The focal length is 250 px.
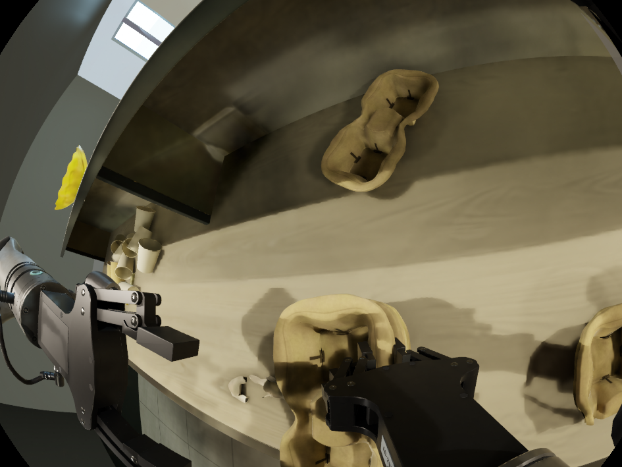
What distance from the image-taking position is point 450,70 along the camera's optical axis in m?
0.315

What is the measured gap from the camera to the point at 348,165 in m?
0.353

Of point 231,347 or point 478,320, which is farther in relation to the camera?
point 231,347

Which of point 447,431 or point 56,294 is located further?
point 56,294

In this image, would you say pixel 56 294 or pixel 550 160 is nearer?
pixel 56 294

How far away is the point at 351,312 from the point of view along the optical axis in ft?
0.615

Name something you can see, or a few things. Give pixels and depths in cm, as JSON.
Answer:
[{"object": "white paper cup", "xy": [149, 258], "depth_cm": 60.8}, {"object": "crumpled paper scrap", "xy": [267, 386], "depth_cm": 30.4}, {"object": "yellow bowl", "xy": [80, 163], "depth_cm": 44.5}]

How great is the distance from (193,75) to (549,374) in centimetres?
65.4

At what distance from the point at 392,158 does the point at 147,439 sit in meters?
0.337

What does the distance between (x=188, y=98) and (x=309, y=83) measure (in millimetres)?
234

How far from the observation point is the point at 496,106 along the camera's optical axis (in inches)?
10.18

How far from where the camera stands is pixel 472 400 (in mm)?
76

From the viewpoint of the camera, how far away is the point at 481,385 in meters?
0.186

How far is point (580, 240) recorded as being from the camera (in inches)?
6.43

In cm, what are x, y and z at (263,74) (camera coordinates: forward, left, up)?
(36.3, 8.1, 27.0)

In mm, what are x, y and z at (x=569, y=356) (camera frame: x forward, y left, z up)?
(138, -268, -126)

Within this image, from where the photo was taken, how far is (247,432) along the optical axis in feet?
1.038

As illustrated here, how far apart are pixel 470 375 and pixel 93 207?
1.352 meters
